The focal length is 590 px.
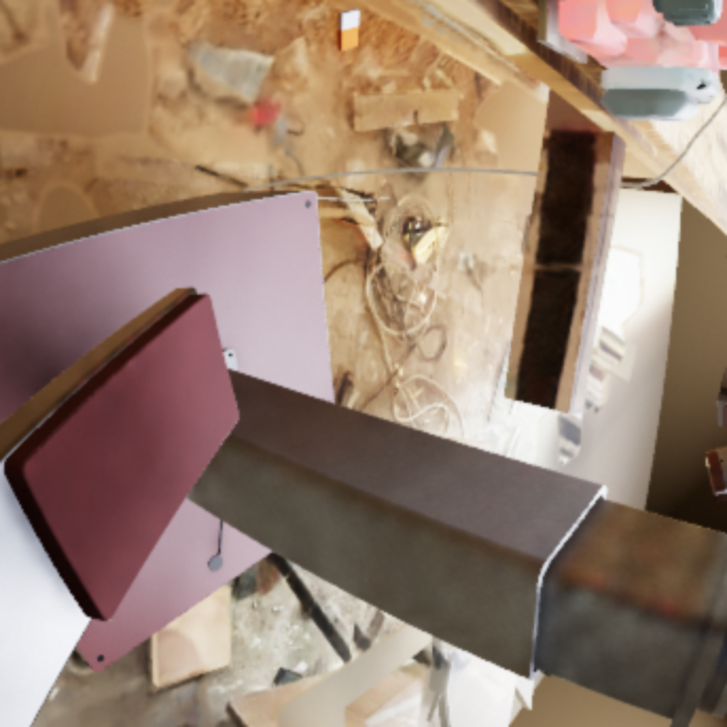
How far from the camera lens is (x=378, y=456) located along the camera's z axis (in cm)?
56.9

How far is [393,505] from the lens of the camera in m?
0.492

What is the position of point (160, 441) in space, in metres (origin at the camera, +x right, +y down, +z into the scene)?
(-0.026, 0.009, 0.071)

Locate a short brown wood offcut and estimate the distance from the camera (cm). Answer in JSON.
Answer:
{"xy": [380, 117], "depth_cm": 138.8}

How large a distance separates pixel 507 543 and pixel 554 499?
0.073 m

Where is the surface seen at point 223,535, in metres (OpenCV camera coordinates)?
(-0.230, 0.269, 0.909)

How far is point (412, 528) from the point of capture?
0.472m

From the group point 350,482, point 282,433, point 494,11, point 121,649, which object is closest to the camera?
point 494,11

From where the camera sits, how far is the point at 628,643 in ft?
1.214

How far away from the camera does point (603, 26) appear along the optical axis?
10.82 inches

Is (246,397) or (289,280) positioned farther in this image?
(289,280)

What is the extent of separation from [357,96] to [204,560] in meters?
1.064

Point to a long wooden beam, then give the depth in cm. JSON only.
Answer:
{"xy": [562, 261], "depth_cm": 52.2}

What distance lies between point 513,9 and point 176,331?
312 mm

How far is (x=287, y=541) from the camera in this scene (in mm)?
616

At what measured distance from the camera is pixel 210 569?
0.893 meters

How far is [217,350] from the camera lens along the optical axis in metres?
0.087

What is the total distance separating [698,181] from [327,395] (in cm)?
68.9

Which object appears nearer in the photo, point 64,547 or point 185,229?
point 64,547

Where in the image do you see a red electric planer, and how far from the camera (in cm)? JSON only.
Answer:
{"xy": [634, 24], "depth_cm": 27.4}
